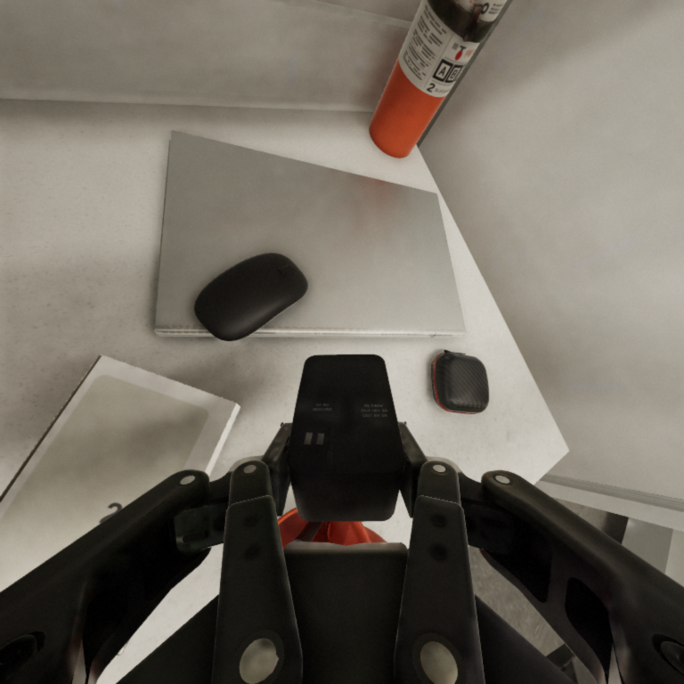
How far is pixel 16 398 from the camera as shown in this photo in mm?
205

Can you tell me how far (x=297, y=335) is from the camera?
280 mm

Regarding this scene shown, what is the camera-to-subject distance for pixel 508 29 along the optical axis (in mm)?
349

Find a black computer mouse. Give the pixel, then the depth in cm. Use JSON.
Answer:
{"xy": [246, 299], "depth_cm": 23.3}

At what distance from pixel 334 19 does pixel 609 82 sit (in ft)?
1.050

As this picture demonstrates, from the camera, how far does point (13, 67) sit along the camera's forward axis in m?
0.244

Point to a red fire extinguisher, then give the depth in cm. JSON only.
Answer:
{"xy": [423, 85], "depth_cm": 32.9}

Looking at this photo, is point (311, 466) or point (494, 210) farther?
point (494, 210)

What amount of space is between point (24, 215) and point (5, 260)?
0.046 meters

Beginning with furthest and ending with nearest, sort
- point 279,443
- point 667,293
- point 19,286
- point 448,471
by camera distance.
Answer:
point 667,293
point 19,286
point 279,443
point 448,471

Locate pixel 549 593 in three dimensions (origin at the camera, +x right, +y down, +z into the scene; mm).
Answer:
(52, 63, 66)

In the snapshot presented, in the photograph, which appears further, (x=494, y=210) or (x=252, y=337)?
(x=494, y=210)

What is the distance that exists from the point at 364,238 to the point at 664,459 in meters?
0.506

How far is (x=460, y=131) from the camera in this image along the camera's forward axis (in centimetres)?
44.2

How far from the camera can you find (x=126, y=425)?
0.500 feet

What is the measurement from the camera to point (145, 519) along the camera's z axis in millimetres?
68

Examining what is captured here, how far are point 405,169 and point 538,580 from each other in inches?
19.51

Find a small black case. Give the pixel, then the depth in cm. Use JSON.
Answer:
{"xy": [463, 394], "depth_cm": 31.1}

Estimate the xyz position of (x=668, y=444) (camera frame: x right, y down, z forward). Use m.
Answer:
(0.436, 0.137, 0.348)

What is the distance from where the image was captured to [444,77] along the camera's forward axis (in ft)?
1.054
